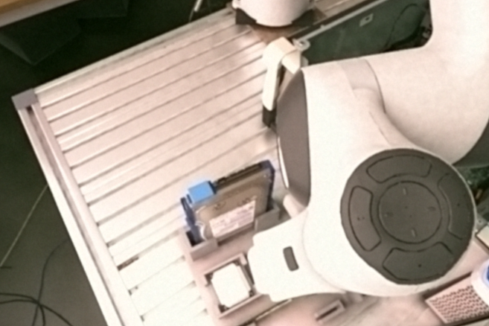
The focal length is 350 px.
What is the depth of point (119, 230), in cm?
53.0
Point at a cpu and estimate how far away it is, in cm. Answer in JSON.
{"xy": [231, 286], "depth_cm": 46.9}
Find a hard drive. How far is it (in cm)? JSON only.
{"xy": [206, 216], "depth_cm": 40.9}
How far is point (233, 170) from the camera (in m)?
0.59
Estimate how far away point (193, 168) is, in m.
0.59
